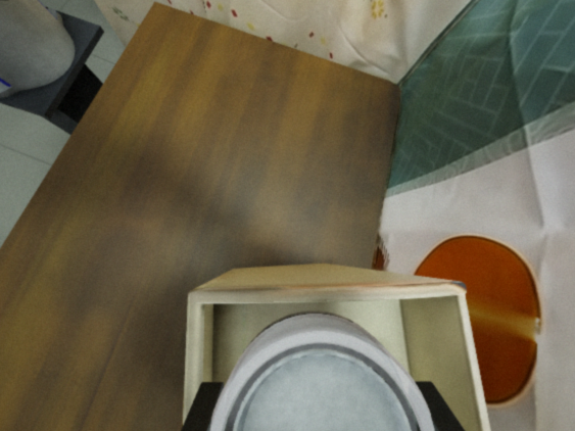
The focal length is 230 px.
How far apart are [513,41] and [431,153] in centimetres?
14.7

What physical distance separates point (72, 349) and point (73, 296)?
0.073 metres

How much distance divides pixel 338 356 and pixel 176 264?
36.0 centimetres

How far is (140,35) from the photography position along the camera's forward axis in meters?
0.438

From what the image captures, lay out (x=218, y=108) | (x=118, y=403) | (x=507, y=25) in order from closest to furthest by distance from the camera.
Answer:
(x=507, y=25) < (x=118, y=403) < (x=218, y=108)

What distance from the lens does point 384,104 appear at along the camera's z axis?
47.3 cm

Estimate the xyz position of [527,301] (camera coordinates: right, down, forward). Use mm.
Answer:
(197, 69, 188)

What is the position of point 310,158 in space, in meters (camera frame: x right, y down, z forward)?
(0.047, -0.111, 0.435)

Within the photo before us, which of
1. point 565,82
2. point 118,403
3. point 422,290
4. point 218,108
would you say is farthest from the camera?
point 218,108

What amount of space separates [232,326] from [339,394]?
3.99 inches

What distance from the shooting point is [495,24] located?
0.234m

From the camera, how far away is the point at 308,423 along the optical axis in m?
0.078

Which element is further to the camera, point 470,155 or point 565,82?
point 470,155

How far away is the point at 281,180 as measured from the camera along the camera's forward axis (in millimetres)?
422

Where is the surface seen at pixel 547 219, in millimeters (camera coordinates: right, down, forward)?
(216, 2, 186)

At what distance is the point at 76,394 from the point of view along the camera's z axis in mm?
341

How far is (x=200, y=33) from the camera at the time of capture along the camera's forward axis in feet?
1.486

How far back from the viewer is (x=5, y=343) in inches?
13.44

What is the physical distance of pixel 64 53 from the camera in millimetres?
395

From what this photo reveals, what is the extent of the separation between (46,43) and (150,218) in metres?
0.324

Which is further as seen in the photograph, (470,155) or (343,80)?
(343,80)

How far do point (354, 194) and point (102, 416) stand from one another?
50.6cm

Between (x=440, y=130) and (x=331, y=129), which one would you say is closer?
(x=440, y=130)
